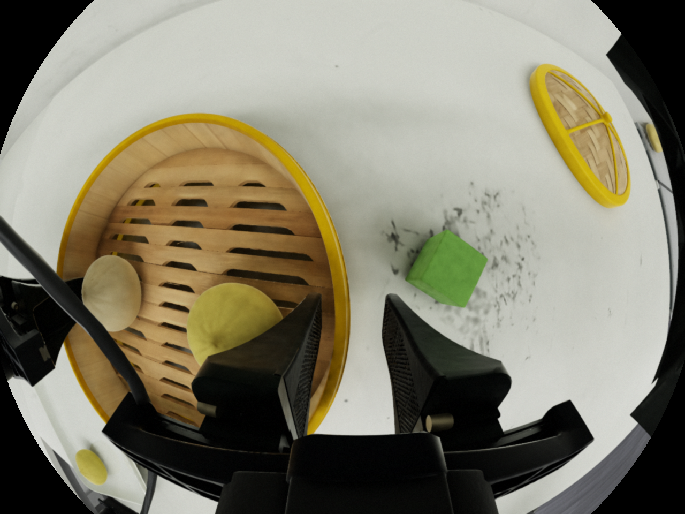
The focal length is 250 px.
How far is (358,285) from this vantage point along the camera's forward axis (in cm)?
16.1

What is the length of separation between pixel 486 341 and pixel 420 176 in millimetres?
134

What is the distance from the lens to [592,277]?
16.5 cm

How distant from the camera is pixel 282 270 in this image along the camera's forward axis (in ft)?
0.440

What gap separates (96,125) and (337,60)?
0.325 m

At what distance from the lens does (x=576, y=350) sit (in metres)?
0.157

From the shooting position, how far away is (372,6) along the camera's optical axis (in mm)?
196

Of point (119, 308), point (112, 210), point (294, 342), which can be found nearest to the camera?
point (294, 342)

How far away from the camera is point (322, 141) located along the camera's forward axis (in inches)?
6.76

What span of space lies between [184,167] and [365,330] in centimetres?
17.0

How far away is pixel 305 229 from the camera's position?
137 millimetres

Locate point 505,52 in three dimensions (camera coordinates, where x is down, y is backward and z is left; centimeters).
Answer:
(-27.1, -19.4, -21.6)

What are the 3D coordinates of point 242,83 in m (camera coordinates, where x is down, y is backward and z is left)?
(-0.162, -0.178, 0.094)

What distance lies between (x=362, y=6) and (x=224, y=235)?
12.77 inches

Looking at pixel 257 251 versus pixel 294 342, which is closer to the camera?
pixel 294 342

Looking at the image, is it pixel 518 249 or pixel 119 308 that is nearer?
pixel 119 308

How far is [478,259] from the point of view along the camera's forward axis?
0.130 metres
